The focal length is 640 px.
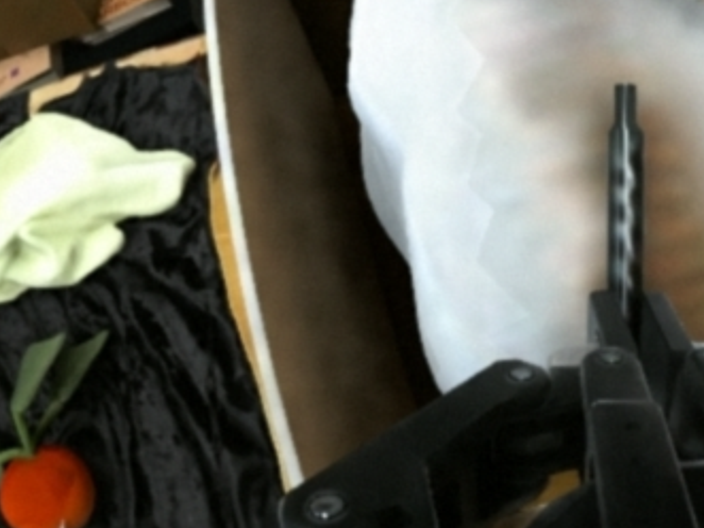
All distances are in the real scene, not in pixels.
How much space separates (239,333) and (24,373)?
0.634 ft

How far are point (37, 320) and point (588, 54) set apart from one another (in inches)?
21.68

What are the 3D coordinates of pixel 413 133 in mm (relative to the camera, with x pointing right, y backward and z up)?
(17, -186, 38)

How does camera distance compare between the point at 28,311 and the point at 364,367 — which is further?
the point at 28,311

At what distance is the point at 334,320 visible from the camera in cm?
28.1

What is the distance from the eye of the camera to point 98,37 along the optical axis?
113.9cm

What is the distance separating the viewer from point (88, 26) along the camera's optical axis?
1.078 metres

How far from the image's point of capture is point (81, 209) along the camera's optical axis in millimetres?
539

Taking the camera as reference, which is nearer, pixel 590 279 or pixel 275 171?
pixel 590 279

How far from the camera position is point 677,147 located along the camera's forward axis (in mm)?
157

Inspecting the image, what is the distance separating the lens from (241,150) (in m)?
0.211

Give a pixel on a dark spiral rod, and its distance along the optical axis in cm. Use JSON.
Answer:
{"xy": [632, 205], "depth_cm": 15.0}

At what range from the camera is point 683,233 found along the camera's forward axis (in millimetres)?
156

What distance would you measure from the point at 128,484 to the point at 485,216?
0.439 meters

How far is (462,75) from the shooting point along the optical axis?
171mm

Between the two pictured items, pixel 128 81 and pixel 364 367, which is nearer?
pixel 364 367

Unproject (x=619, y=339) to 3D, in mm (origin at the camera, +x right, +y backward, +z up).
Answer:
(57, -129, -16)
